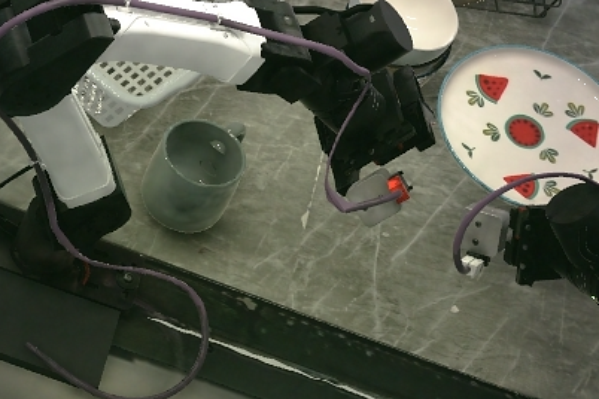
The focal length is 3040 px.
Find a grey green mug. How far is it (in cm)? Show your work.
Position in the image: (181, 164)
Edge pixels: (167, 226), (218, 123)
Apparent size = sqrt((218 - 167)^2 + (226 - 123)^2) = 115 px
Physical size: about 11.6 cm
Distance = focal length * physical size / apparent size = 3040 * 11.6 / 115 = 306.6 cm
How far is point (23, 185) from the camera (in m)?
3.05
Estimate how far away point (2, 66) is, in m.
2.65
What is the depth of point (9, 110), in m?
2.67
